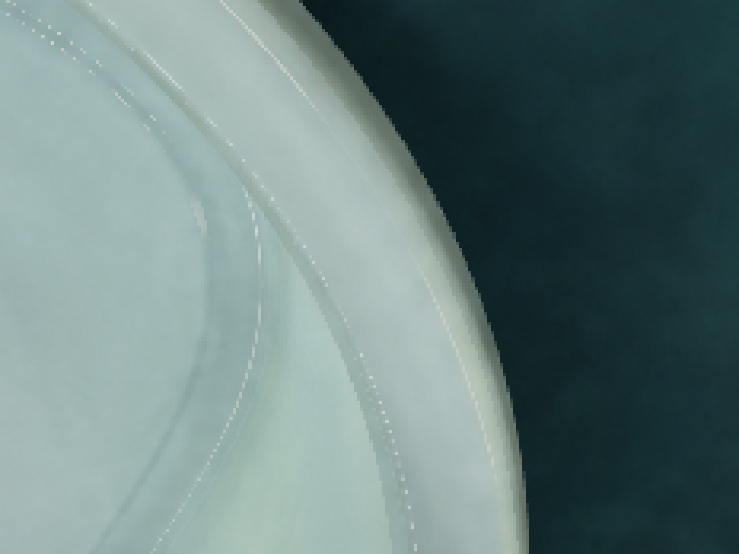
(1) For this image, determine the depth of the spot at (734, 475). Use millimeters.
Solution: 323
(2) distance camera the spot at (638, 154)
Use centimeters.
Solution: 29.3
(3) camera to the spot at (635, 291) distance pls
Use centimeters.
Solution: 30.5
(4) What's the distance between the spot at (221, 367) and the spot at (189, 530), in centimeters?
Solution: 3.3
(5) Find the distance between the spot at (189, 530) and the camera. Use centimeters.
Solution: 32.3
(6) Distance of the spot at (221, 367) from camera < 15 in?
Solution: Yes.
